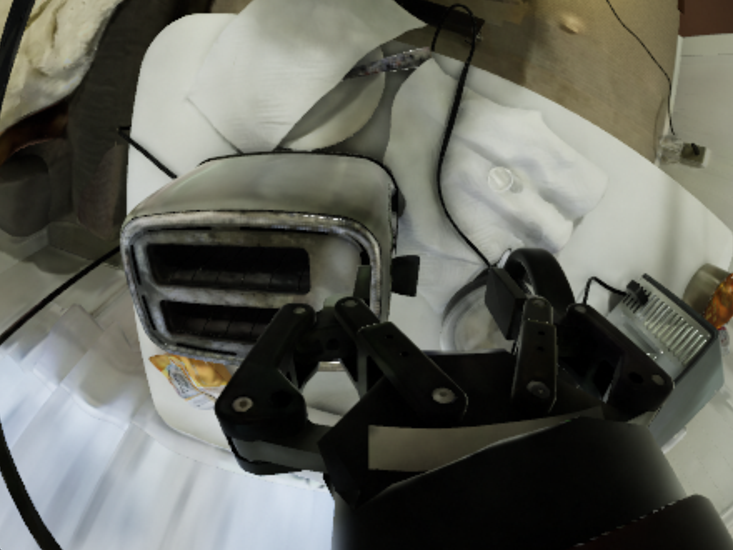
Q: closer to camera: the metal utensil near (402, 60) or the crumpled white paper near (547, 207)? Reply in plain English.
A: The metal utensil is nearer.
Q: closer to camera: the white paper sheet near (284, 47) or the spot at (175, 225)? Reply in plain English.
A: The spot at (175, 225) is nearer.
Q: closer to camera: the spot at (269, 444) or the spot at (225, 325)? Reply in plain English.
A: The spot at (269, 444) is nearer.
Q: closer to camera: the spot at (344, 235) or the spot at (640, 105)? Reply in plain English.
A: The spot at (344, 235) is nearer.
